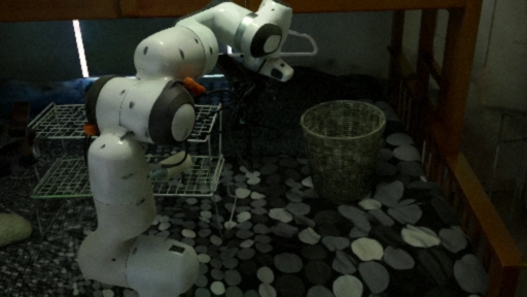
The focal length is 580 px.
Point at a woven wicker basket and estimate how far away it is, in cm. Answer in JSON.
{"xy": [327, 182], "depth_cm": 193.3}
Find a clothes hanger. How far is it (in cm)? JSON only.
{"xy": [310, 38], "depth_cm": 179.0}
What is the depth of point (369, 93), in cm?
271.2
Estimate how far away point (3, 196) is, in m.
2.101
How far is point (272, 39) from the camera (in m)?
1.333
